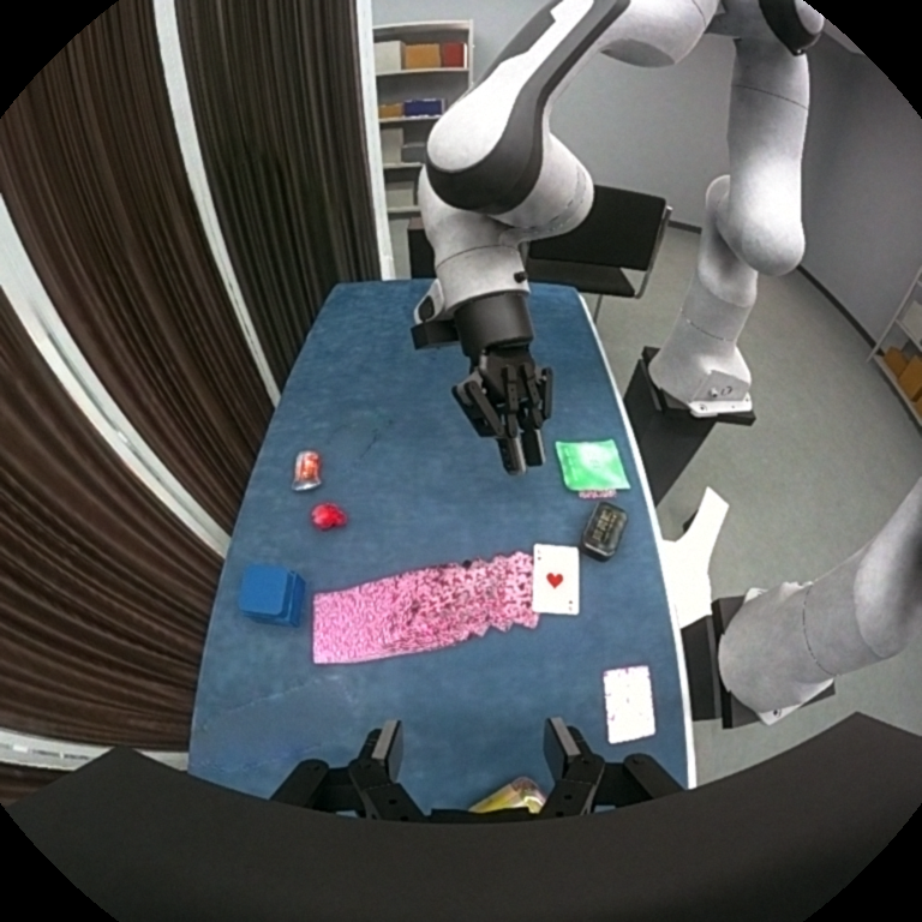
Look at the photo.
- How far must I push the gripper forward so the fingertips line up with the blue block at <270, 586>?
- 23.8 cm
- Give the along-axis distance from the fingertip plane to the surface at <654, 617>.
- 27.3 cm
- does the playing card at <562, 561> fall within 22 cm of gripper tips
- No
- To point my fingers straight at the blue block at <270, 586>, up or down in my image?
- Up
- What planar nudge makes the fingers point straight at the surface at <654, 724>?
- Right: 21.4 cm, then down: 14.0 cm
- The surface at <627, 696>: nearer than 20 cm to the end effector's fingertips?
- No
- Tell me whether the blue block at <270, 586> sits left of the fingers.
- Yes
- Along the approach direction, how far is the surface at <654, 724> past the fingertips?
- 21.1 cm
